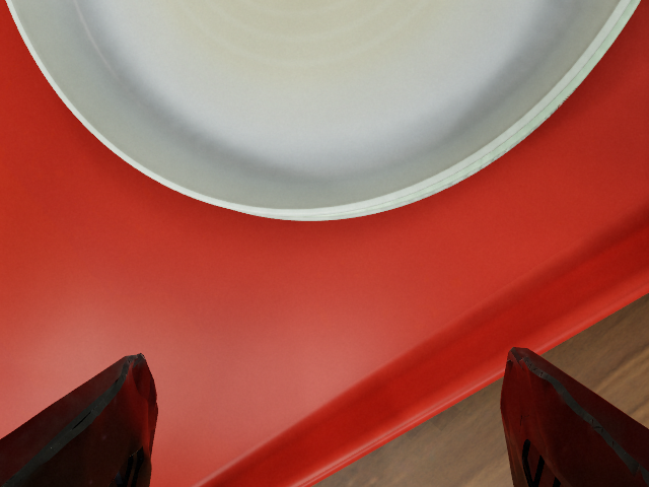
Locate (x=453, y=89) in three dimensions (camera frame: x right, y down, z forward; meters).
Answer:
(0.036, -0.042, 0.151)

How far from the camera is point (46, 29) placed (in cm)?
16.9

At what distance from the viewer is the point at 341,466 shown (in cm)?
17.4

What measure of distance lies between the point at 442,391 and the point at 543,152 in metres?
0.07

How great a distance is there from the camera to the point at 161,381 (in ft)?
0.69

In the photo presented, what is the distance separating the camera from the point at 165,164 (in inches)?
6.53

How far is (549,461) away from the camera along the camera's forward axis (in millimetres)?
73

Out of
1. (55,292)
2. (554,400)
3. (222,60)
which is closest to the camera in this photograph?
(554,400)

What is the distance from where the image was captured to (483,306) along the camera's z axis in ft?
0.56

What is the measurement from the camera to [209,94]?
0.17 metres

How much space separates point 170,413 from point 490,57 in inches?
6.61

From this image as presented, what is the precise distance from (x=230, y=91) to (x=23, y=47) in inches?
3.89

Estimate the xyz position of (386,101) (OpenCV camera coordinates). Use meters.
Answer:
(0.018, -0.041, 0.157)

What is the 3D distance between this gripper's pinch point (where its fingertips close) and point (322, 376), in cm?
9.6

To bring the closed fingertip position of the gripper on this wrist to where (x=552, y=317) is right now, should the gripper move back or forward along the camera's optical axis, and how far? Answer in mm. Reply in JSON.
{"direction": "forward", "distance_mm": 55}

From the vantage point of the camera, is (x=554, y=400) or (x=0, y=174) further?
(x=0, y=174)

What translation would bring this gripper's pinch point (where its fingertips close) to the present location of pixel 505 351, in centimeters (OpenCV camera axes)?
(5.0, 0.8, 5.8)

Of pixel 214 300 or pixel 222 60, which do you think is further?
pixel 214 300

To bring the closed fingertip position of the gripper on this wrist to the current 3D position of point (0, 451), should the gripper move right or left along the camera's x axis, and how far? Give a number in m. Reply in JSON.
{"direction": "left", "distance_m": 0.037}

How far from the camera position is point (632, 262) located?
14.5 centimetres

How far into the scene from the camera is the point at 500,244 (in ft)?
0.54

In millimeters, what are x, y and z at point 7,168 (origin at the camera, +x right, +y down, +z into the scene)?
(-127, -30, 219)

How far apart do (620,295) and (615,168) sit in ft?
0.12

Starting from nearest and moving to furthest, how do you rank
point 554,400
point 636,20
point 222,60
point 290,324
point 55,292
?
point 554,400 < point 636,20 < point 222,60 < point 290,324 < point 55,292

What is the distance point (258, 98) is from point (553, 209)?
0.09 metres

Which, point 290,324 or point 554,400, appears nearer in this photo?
point 554,400
